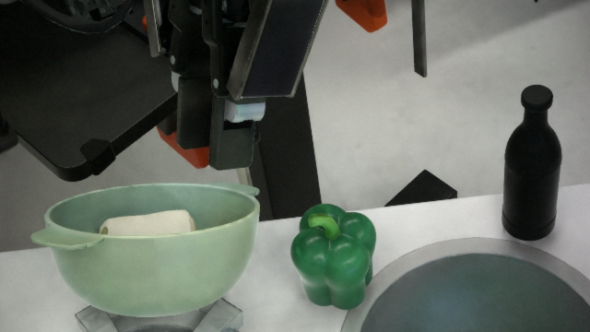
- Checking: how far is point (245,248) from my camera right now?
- approximately 23.5 inches
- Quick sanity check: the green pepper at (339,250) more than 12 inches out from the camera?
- yes
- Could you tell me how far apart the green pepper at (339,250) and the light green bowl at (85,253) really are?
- approximately 5.4 inches
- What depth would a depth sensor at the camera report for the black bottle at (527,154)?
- approximately 23.8 inches
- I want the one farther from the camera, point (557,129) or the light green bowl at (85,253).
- point (557,129)
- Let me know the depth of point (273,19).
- approximately 18.7 inches
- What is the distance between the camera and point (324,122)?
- approximately 75.3 inches
